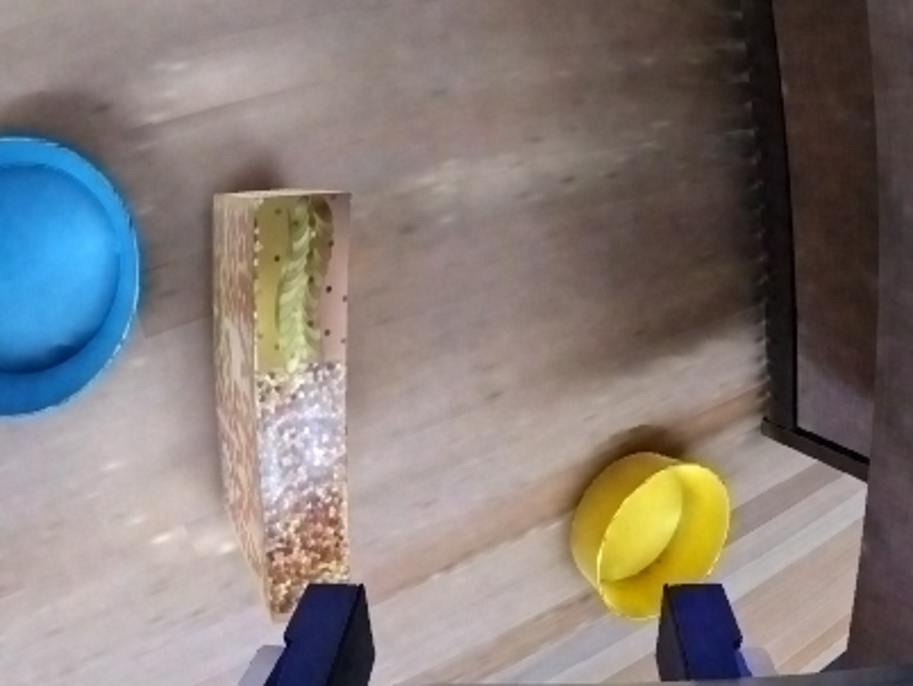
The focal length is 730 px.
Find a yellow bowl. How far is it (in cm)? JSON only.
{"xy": [618, 534], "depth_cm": 52.0}
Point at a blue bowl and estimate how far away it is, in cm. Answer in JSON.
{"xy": [62, 278], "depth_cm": 28.3}
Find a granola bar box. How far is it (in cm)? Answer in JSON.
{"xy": [298, 375], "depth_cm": 24.6}
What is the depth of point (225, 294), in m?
0.293
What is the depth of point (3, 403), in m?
0.258
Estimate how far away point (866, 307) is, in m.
0.437
